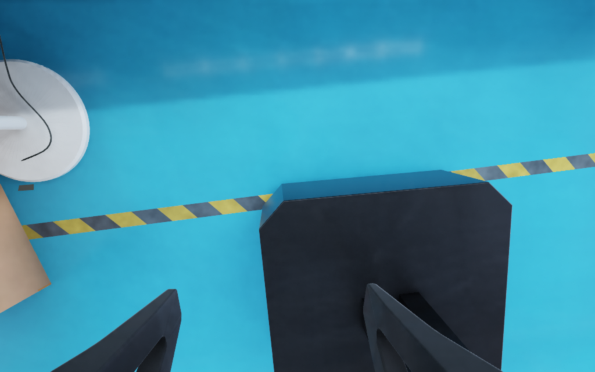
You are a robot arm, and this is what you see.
Looking through the camera, the surface at (432, 244) is about 72.5 centimetres away.
Looking through the camera, the surface at (46, 220) is about 88.8 centimetres away.
The depth of the surface at (46, 247) is 90.4 centimetres.
The range from the camera to the surface at (456, 218) is 71.6 centimetres.
In camera coordinates, the surface at (500, 360) has a depth of 80.4 centimetres.
The camera sees the surface at (506, 108) at a depth of 92.3 centimetres.
